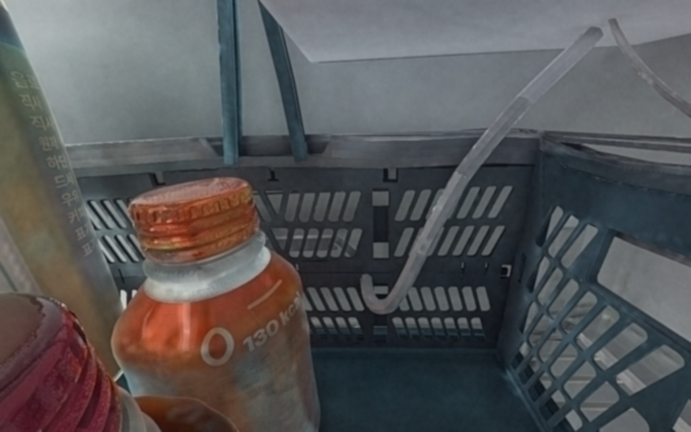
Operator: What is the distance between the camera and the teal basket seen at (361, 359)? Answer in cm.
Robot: Around 17.6 centimeters.
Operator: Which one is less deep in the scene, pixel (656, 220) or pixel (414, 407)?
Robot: Pixel (656, 220).
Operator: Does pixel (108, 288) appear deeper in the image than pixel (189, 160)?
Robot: No.
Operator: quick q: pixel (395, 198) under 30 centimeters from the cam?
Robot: Yes.
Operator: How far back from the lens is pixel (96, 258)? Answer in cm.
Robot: Around 11.1 centimeters.
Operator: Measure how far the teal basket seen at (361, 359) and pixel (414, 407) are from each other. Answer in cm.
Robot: Around 4.3 centimeters.
